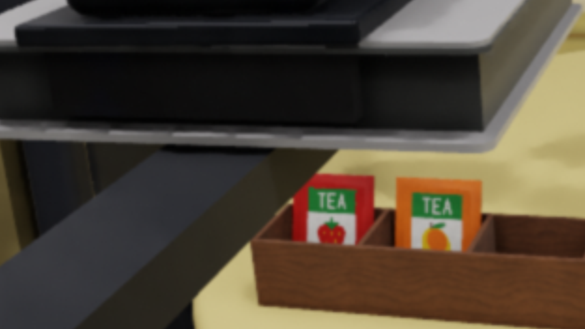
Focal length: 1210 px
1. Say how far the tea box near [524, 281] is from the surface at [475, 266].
3.4 cm
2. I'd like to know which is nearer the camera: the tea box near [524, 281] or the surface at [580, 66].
The tea box near [524, 281]
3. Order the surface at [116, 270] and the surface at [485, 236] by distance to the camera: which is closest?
The surface at [116, 270]
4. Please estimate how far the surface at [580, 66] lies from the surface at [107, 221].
106.1 cm
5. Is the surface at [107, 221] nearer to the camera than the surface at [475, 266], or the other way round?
The surface at [107, 221]
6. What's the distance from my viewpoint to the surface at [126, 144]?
99.3 cm
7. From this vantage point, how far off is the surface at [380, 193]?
105.2 cm
